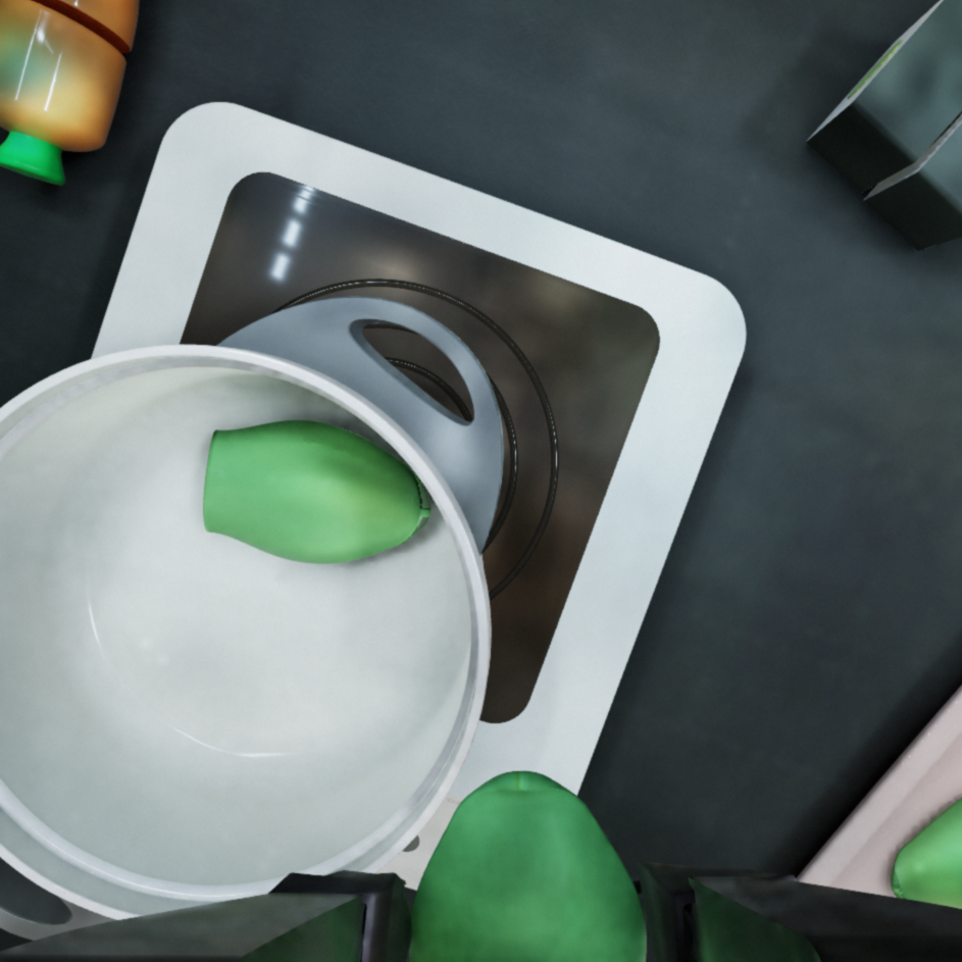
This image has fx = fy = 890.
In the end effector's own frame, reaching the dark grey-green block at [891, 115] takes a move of 8.9 cm to the right, 14.5 cm up and 7.8 cm forward.
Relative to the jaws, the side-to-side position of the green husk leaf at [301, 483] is 5.2 cm to the left.
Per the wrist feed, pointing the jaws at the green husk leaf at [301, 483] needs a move up.
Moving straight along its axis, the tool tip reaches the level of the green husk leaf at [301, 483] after 7.2 cm.
